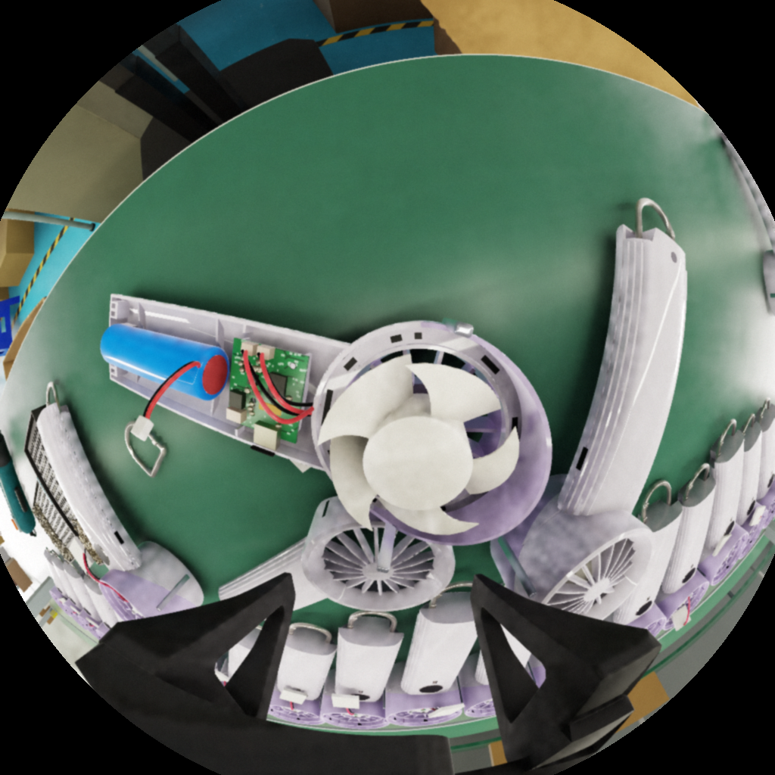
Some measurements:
Compute the distance along the gripper's forward axis from the finger tips to the spot at pixel [101, 415]. Measure in m.

0.020 m

Compute the distance along the gripper's forward axis from the finger tips to the spot at pixel [303, 478]. Measure in m.

0.025 m

Compute the distance along the gripper's forward axis from the finger tips to the spot at pixel [363, 531]. Measure in m.

0.031 m

How should I move, left or right, to get my gripper in line with the spot at pixel [101, 415]?

left

